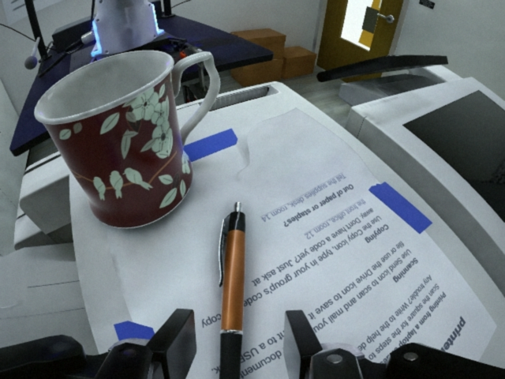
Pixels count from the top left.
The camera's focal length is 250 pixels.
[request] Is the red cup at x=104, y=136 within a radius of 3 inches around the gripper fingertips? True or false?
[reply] false
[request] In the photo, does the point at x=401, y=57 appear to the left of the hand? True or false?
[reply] false
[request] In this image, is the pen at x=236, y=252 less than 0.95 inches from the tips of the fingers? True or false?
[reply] false
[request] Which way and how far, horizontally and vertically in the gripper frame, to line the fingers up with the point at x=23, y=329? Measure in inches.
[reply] left: 8.3 inches; down: 2.7 inches
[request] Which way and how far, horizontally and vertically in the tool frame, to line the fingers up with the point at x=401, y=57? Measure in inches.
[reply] right: 9.4 inches; up: 11.3 inches
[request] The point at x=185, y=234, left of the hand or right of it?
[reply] left
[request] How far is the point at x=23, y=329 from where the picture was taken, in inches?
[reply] 5.4 inches
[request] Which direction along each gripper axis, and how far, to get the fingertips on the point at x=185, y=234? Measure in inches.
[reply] left: 1.6 inches; up: 1.4 inches; forward: 2.7 inches
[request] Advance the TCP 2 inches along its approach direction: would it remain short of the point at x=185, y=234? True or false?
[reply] true
